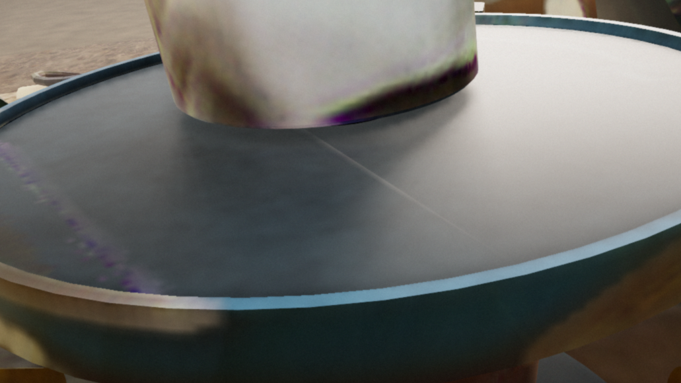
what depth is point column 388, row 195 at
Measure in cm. 8.8 cm
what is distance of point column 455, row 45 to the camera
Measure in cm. 11.1 cm
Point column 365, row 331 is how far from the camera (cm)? 6.4 cm
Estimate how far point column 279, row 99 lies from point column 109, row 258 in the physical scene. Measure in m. 0.036 m
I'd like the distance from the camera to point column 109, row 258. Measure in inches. 3.1 in
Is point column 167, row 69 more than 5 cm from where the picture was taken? yes
